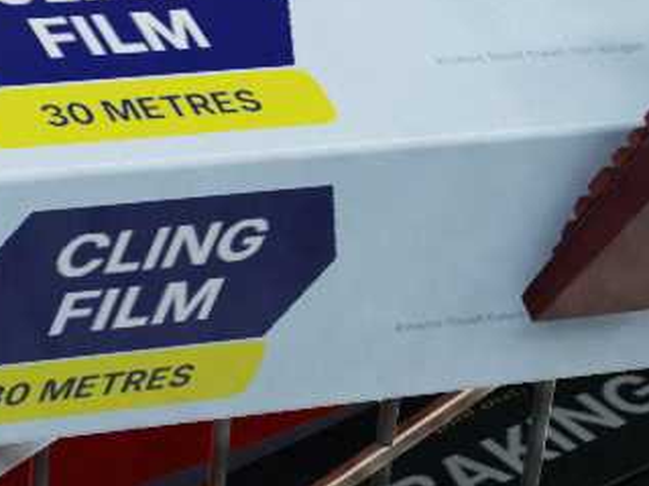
Operator: Less than 30 cm between the lens and pixel (281, 147)? (Y/N)
Robot: N
Operator: How far away does pixel (190, 9) sit from the point where this was shot?
Robot: 56.7 cm
Operator: Along the viewing direction, how far away is pixel (609, 123)?
Robot: 57.9 cm
Operator: More than 80 cm between the camera and pixel (334, 35)? (Y/N)
Robot: N
Operator: Measure pixel (609, 123) to pixel (300, 214), straight line.
Robot: 4.1 cm
Operator: What's the range from the camera to pixel (300, 214)?
Robot: 56.3 cm
Operator: Pixel (23, 395): more than 94 cm from the lens or not? (Y/N)
Robot: N
Operator: What is the distance between the camera and pixel (409, 484)?
Robot: 103.3 cm
